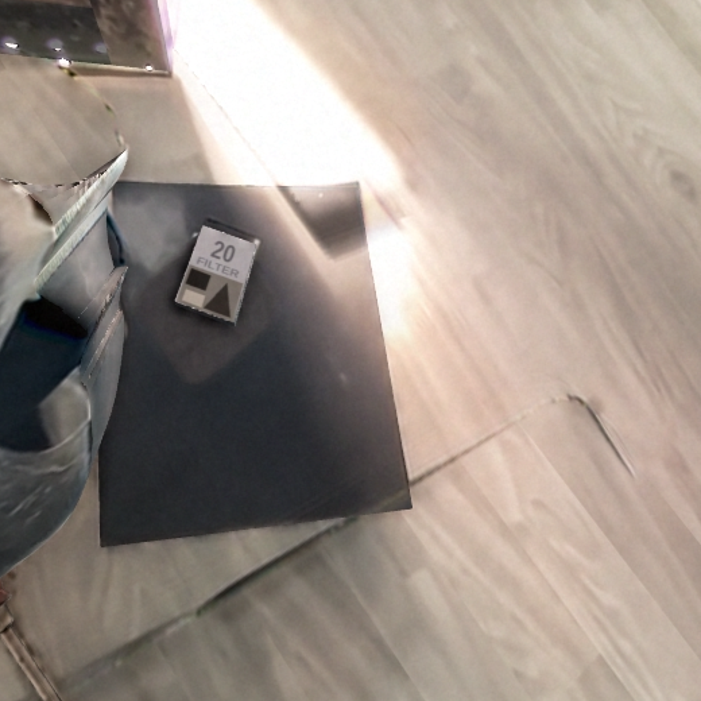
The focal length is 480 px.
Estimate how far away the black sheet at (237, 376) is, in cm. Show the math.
True span ≈ 28.4 cm
Edge pixels: (214, 184), (256, 528)
Span in the image = sqrt((256 - 214)^2 + (528 - 184)^2) = 347 px
Distance = focal length * true span / span in the image = 480 * 28.4 / 347 = 39.3 cm
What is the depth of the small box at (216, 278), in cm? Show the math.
True span ≈ 7.1 cm
Edge pixels: (204, 315), (232, 235)
Span in the image = sqrt((232 - 204)^2 + (315 - 235)^2) = 85 px
Distance = focal length * true span / span in the image = 480 * 7.1 / 85 = 40.1 cm
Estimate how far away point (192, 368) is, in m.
0.378
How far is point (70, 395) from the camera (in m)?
0.273
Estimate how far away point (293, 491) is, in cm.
36.4
